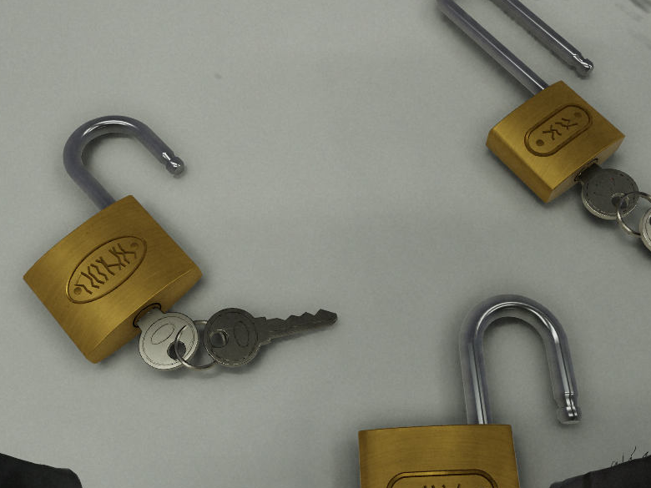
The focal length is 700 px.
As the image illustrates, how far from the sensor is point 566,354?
0.587 ft

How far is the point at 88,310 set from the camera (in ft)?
0.602

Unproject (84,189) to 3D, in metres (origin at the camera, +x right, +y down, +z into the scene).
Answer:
(-0.069, -0.016, 0.203)

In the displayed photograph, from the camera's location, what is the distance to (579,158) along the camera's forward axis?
0.195 meters

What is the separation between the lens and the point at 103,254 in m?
0.189

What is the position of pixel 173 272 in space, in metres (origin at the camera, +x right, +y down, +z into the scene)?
(-0.040, 0.008, 0.187)

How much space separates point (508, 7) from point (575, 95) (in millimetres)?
45

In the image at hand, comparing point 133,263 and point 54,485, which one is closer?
point 54,485

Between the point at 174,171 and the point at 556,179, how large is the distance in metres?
0.110

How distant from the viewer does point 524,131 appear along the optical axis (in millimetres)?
200

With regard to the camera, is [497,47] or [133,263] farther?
[497,47]

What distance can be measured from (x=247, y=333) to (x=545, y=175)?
0.093 meters

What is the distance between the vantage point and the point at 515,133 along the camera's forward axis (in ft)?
0.658

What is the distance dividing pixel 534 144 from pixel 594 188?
2.1 cm

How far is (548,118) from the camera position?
0.201m

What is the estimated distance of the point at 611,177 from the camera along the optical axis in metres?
0.199

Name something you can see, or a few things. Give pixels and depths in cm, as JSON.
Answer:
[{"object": "brass padlock", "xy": [389, 465], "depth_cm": 16.4}, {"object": "silver keys", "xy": [598, 188], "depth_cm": 19.8}]
